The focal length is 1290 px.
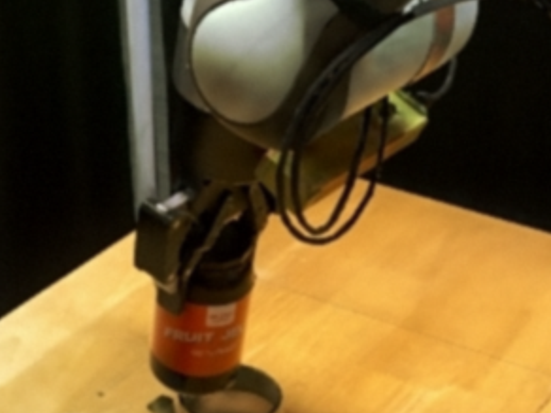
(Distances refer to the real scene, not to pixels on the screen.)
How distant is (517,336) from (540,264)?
5.00 inches

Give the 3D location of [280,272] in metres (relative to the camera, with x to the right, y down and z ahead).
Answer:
(0.004, 0.063, 1.228)

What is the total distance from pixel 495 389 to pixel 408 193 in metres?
0.344

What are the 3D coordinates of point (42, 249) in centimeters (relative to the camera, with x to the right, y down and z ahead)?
(-28.7, 5.3, 157.9)

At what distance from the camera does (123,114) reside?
1.606m

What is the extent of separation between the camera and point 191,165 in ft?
2.767

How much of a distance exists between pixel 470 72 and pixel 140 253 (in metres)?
0.545

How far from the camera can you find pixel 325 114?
0.654 metres

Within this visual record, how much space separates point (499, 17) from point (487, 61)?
0.046 m

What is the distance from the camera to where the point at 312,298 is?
1.188 meters

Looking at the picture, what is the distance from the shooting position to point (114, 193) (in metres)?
1.639

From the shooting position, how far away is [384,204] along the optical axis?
53.05 inches

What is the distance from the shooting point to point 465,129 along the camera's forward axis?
1.329 metres

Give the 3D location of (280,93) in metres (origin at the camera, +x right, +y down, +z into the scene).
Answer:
(0.002, -0.056, 0.647)

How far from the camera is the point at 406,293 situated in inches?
47.13

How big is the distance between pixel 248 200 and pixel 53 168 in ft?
2.274

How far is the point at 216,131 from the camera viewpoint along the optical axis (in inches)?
32.30
